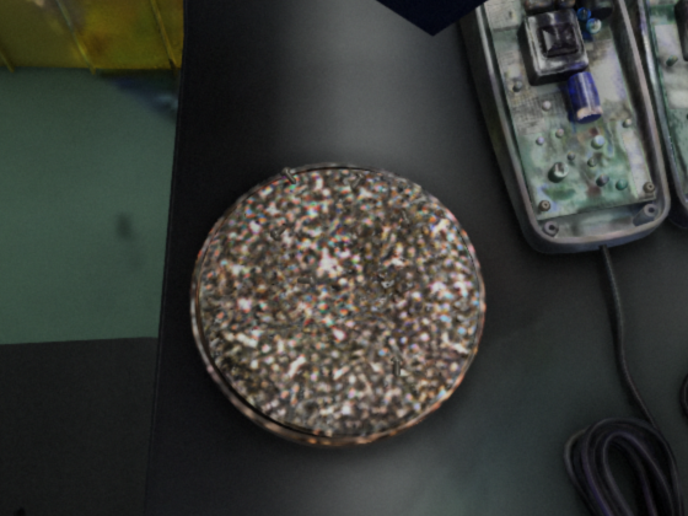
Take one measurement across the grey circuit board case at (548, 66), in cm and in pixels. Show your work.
Physical span ≈ 7.9 cm
Edges: (475, 86), (636, 44)
Apparent span = sqrt((636 - 475)^2 + (86 - 44)^2) = 166 px
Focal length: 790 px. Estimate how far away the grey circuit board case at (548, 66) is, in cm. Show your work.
Distance from the camera = focal length * physical span / apparent span = 790 * 7.9 / 166 = 37.6 cm
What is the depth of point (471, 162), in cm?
40.8
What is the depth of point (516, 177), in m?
0.377
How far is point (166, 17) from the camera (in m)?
1.180
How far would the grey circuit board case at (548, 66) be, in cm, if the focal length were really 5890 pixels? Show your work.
Distance from the camera = focal length * physical span / apparent span = 5890 * 7.9 / 166 = 280.3 cm
